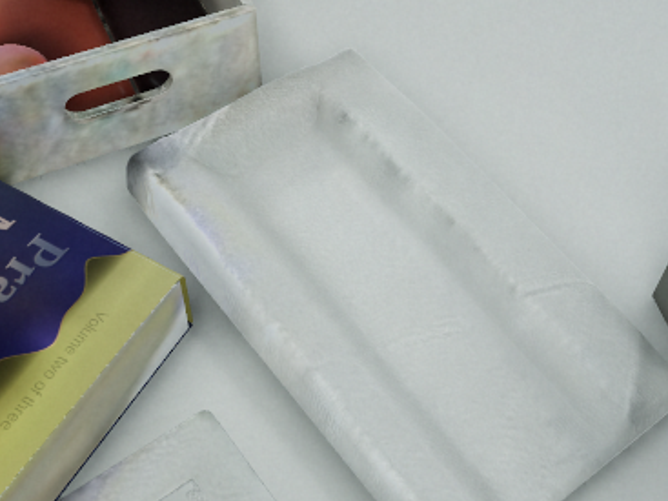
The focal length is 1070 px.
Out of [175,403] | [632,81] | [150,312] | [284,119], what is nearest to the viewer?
[150,312]

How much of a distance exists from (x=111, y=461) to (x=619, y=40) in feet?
1.080

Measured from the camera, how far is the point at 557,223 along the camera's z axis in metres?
0.487

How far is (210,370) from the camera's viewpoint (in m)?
0.446

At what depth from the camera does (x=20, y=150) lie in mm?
481

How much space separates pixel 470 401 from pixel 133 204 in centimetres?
18.0

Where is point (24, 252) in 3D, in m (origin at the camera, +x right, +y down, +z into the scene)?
(-0.119, 0.001, 0.423)

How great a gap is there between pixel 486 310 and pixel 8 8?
0.271m

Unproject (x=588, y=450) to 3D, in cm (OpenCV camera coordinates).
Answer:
(10.0, 7.9, 41.2)

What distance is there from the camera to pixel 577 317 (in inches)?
16.69

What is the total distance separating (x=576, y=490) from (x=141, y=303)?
185 mm

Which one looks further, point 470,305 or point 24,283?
point 470,305

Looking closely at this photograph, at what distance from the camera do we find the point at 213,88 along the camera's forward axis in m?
0.500

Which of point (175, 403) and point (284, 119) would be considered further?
point (284, 119)

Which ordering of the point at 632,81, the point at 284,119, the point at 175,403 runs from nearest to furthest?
1. the point at 175,403
2. the point at 284,119
3. the point at 632,81

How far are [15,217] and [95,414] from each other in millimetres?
86

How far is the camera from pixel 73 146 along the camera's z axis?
493mm

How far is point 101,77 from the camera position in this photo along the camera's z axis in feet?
1.527

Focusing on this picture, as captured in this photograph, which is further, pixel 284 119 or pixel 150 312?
pixel 284 119

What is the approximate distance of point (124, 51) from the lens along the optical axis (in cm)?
45.9

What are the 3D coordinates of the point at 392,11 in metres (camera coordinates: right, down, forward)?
(0.031, -0.125, 0.559)

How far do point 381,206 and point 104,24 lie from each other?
0.589 feet

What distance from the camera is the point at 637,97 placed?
0.529 meters
